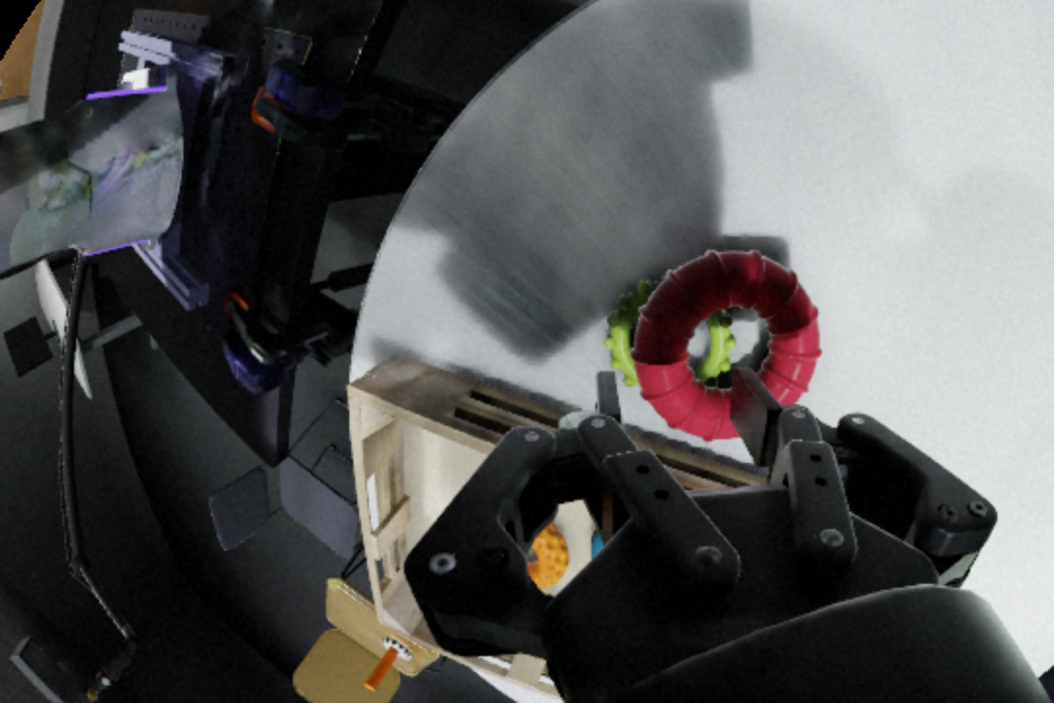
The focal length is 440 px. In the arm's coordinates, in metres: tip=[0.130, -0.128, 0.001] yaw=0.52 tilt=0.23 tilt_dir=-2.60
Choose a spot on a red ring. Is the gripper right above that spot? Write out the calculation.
Red ring: pixel (658, 325)
Where the gripper would land: (679, 362)
Error right in the image ≈ -0.009 m
Error up in the image ≈ 0.018 m
Image right, in the arm's axes = (cos(yaw), sin(yaw)) = (cos(0.52), sin(0.52)) = (0.868, 0.497)
Image up, in the arm's axes = (-sin(yaw), cos(yaw)) = (-0.497, 0.868)
Move = error right × image right + error up × image up = -0.009 × (0.868, 0.497) + 0.018 × (-0.497, 0.868) = (-0.017, 0.011) m
Target = tip + move = (0.130, -0.128) + (-0.017, 0.011) = (0.113, -0.117) m
Distance to move = √((-0.017)² + 0.011²) = 0.02025 m
Lined up (within 0.02 m)? 0.02025 ≥ 0.02, so no
